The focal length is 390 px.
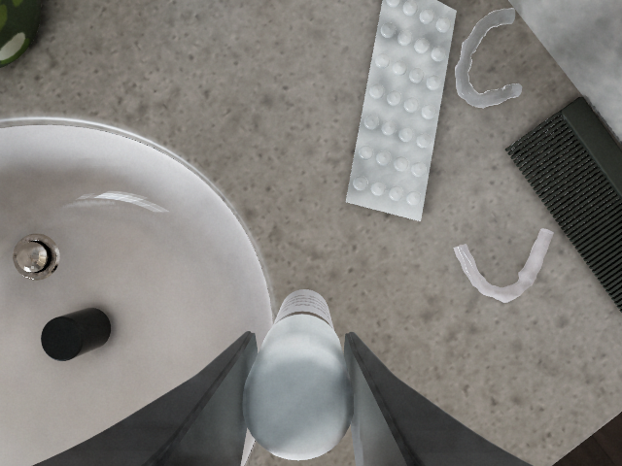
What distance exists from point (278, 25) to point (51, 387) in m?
0.409

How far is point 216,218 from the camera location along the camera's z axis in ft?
1.146

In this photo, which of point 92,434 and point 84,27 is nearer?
point 84,27

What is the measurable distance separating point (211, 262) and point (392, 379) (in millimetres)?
314

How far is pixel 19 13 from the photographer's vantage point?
0.240 m

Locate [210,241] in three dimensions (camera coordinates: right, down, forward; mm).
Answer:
(-95, 8, 368)

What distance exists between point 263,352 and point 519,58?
261mm

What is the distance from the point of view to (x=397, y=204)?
0.841ft

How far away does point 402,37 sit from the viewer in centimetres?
25.3

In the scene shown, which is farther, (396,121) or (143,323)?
(143,323)

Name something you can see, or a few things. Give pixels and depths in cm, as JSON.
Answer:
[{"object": "retainer", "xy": [514, 288], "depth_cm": 25.0}, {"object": "black cap", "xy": [65, 330], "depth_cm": 35.6}, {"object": "blister pack", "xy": [405, 166], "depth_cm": 25.3}, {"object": "black comb", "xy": [590, 135], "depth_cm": 25.4}]

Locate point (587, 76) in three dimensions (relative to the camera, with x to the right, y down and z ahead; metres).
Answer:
(0.173, -0.098, 0.244)

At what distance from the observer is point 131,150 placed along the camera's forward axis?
0.316m

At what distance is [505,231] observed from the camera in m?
0.259

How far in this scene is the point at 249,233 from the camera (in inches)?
10.29

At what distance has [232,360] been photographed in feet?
0.305

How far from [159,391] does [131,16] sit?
0.326m

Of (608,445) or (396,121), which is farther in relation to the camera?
(608,445)
